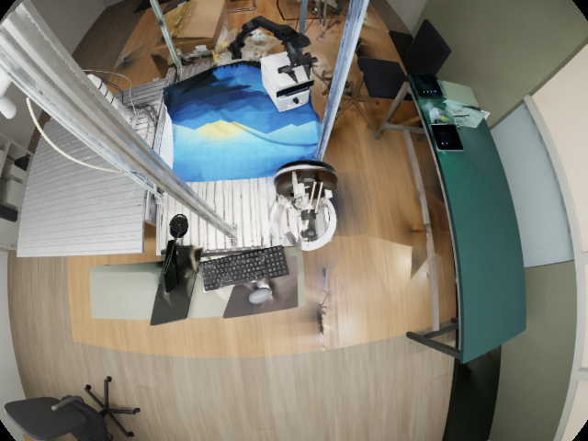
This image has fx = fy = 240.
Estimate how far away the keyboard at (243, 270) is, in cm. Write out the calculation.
True size ≈ 13.1 cm
Edge pixels: (240, 253), (246, 283)
Size in the image = sqrt((246 - 240)^2 + (283 - 253)^2) = 31 px
Distance = focal length * true size / size in the image = 240 * 13.1 / 31 = 101.4 cm
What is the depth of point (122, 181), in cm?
99.5
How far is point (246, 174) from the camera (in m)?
1.097
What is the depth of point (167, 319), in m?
0.919
